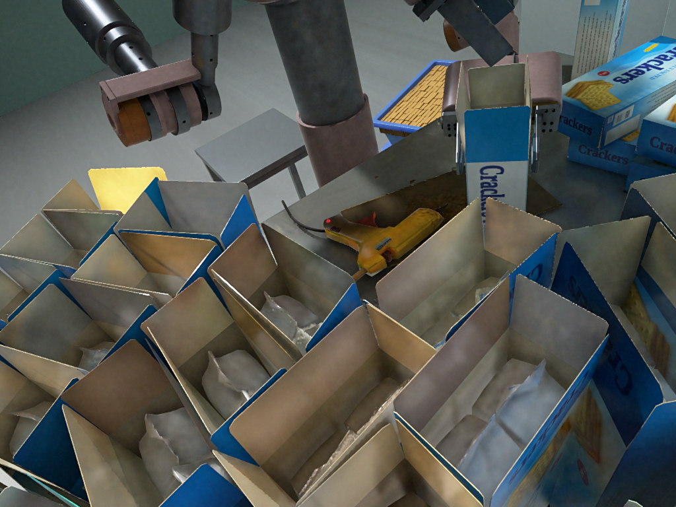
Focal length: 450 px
(1) Given 54 centimetres, is the yellow glue gun at pixel [420, 226] nearer the camera than that?
Solution: no
(2) Quick one: depth of the spot at pixel [84, 269] in centimetres? Number only.
Solution: 38
(3) What's the z-distance of the spot at pixel [119, 362] from the camera in centimetres? Number only.
Solution: 31
(4) Which is the more faraway one, the spot at pixel [633, 311] or the spot at pixel [386, 232]?
Solution: spot at pixel [386, 232]
(5) Could you estimate how far the spot at pixel [515, 218] is from the camera in centimetres? Number only.
Solution: 31
